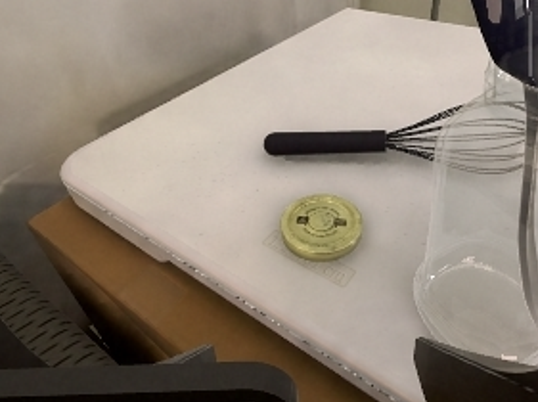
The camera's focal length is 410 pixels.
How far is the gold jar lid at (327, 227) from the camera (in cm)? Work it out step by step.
Actual size ≈ 6.3 cm
Opposite edges: (280, 227), (361, 227)
Size in the image = 361 - 280 = 81 px
Distance from the camera = focal length · actual size / size in the image = 410 · 6.3 / 81 = 31.9 cm
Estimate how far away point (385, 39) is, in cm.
66.1
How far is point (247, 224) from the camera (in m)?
0.341
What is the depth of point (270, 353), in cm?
29.4
